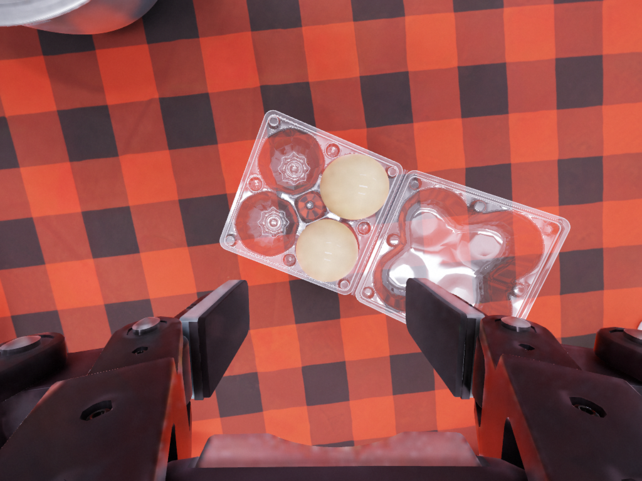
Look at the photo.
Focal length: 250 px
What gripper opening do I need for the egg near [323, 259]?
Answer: About 4.2cm
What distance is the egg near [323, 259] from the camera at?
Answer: About 14.8cm
